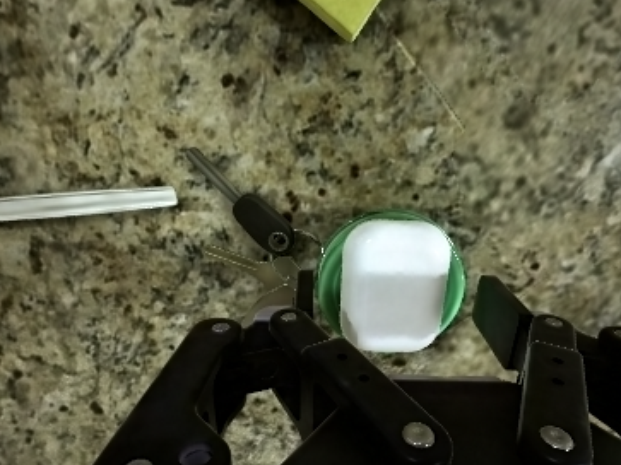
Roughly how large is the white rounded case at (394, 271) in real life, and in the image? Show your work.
Real size ≈ 5.7 cm
Edges: (391, 352), (397, 220)
Size in pixels = √((397 − 391)² + (352 − 220)²) = 132 px
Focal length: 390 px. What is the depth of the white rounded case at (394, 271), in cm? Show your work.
Depth = focal length × real size ÷ size in pixels = 390 × 5.7 ÷ 132 = 16.8 cm
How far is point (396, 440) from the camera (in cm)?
7.0
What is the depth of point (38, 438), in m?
0.235
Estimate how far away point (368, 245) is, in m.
0.154
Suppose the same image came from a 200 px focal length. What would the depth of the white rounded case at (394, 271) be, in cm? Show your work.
Depth = focal length × real size ÷ size in pixels = 200 × 5.7 ÷ 132 = 8.6 cm
